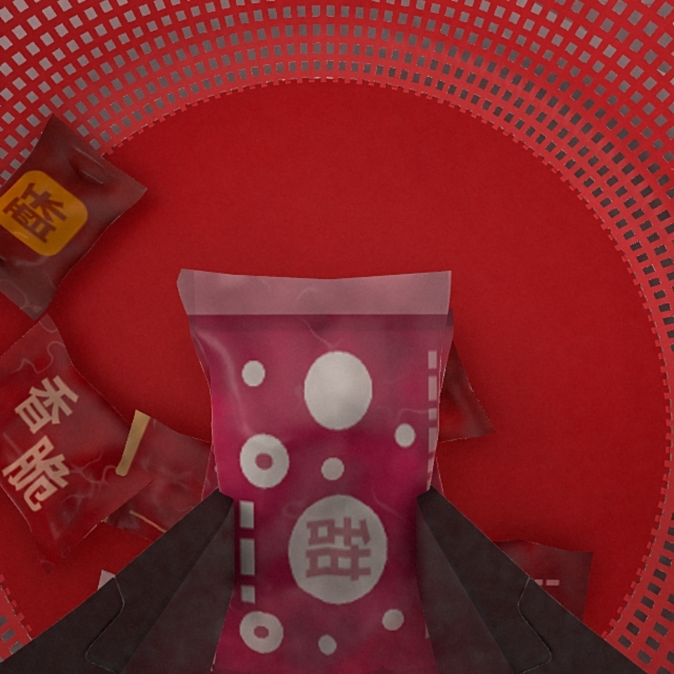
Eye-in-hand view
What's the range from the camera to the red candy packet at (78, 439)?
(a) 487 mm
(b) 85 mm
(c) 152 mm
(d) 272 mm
c

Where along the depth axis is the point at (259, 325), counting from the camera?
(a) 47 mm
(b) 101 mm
b

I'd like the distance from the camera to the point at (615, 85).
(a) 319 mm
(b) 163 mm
b

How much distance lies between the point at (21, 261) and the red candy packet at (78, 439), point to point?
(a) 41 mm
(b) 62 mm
b

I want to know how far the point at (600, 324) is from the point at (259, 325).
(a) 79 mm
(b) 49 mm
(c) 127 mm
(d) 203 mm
c

